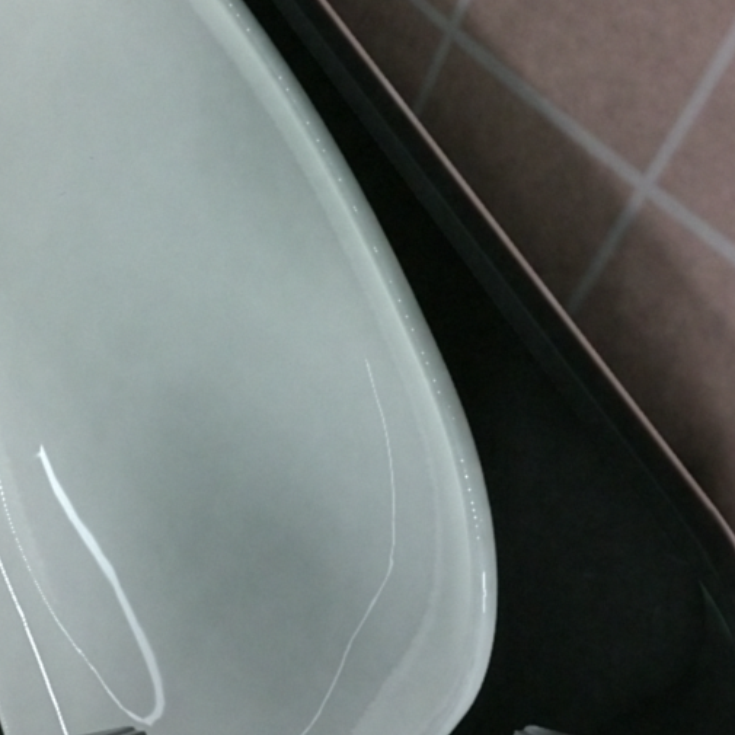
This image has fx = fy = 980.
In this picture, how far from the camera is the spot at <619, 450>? 12.9 cm
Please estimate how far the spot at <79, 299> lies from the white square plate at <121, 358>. 2.3 cm
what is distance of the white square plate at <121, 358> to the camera 24.3 cm
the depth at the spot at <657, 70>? 14.1 cm
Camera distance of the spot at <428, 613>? 16.8 cm
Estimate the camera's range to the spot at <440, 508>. 16.2 cm
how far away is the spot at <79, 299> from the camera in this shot 25.4 cm
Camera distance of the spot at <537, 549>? 16.8 cm
